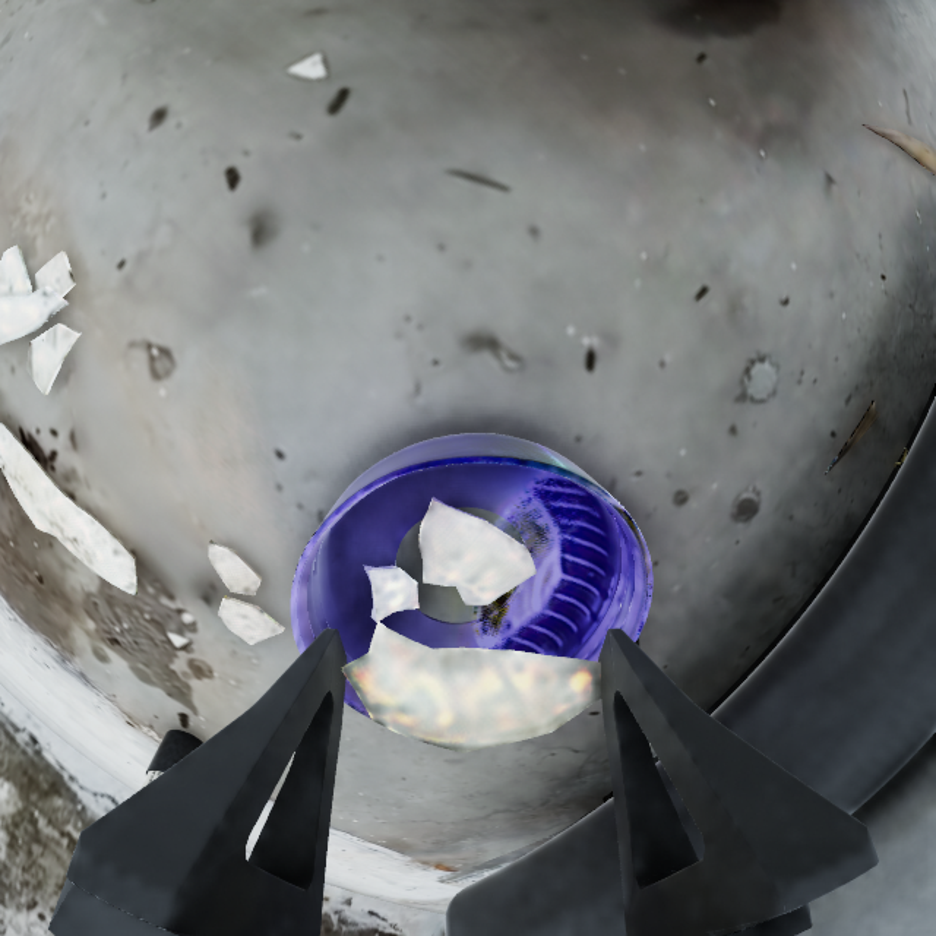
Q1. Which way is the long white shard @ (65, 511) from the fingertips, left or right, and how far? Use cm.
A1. My estimate is 16.2 centimeters to the left.

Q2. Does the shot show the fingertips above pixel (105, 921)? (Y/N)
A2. Y.

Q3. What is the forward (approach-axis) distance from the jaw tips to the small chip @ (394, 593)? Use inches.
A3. 1.3 inches in the pointing direction.

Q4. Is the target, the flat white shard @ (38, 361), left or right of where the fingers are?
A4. left

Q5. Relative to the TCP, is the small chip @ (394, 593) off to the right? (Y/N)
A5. N

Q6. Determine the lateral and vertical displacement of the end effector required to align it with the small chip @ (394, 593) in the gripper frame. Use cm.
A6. You'd move 2.5 centimeters to the left and 1.7 centimeters down.

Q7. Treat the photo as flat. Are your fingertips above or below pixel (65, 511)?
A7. The fingertips appear below pixel (65, 511) in the photo.

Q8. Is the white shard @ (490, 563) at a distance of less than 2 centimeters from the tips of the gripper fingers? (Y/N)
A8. N

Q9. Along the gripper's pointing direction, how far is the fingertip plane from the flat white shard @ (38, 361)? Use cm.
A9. About 5.0 centimeters along the axis.

